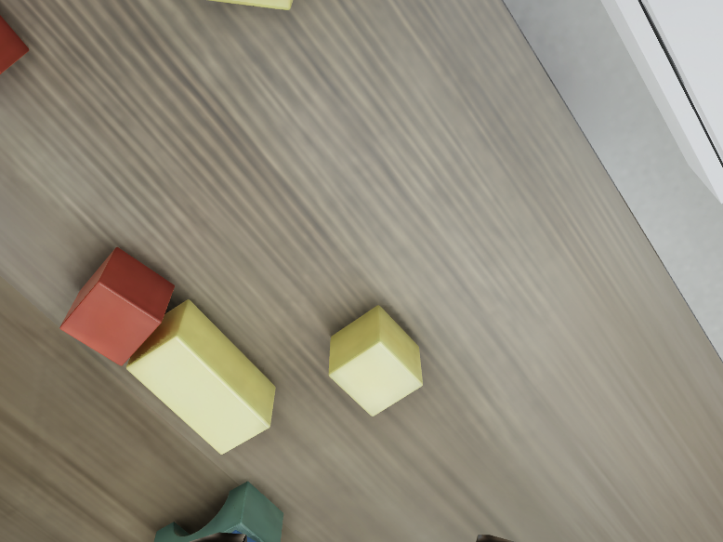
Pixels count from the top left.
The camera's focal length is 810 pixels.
- From the camera, how far is the red cube seen at (x=131, y=317)? [cm] A rough figure will do. Tell me briefly.
- Roughly 32 cm.
- From the camera, how far is the spot at (x=543, y=178)? [cm] A rough figure will do. Tell me briefly.
- Roughly 32 cm.
- From the camera, how far is the spot at (x=447, y=528)? [cm] A rough figure will do. Tell me briefly.
- Roughly 42 cm.
- From the camera, how far is the yellow cube seen at (x=355, y=356)? [cm] A rough figure will do. Tell me briefly.
- Roughly 33 cm.
- From the camera, how far is the spot at (x=403, y=119)? [cm] A rough figure will do. Tell me briefly.
- Roughly 31 cm.
- From the camera, how far is the spot at (x=588, y=509)? [cm] A rough figure will do. Tell me briefly.
- Roughly 41 cm.
- Find the depth of the yellow rectangular block seen at (x=216, y=386). [cm] A rough figure will do. Answer in a sentence.
- It's roughly 34 cm from the lens.
- Now find how far the yellow cube seen at (x=355, y=356) is from the yellow rectangular block seen at (x=216, y=386). [cm] A rough figure will do. Tell me briefly.
- Around 6 cm.
